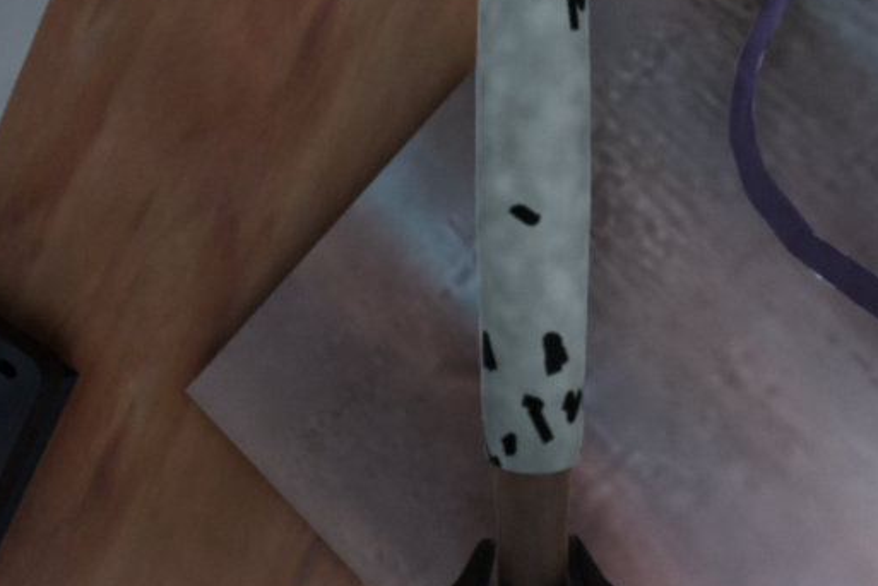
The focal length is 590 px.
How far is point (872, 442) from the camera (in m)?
0.198
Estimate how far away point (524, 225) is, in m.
0.141
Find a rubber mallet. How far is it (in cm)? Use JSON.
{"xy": [521, 184], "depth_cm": 14.1}
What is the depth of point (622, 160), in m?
0.206
